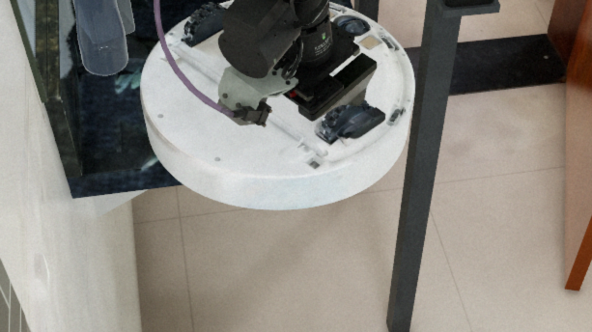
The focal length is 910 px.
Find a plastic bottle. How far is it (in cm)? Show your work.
Pixel: (98, 23)
Edges: (78, 39), (125, 33)
Span in pixels = √((125 − 78)² + (39 − 33)²) = 47 px
Actual span ≈ 6.3 cm
Distance from the camera = focal length × actual span ÷ span in pixels = 910 × 6.3 ÷ 47 = 122.0 cm
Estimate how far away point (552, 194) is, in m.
2.289
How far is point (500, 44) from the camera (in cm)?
264.8
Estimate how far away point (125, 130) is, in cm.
120.5
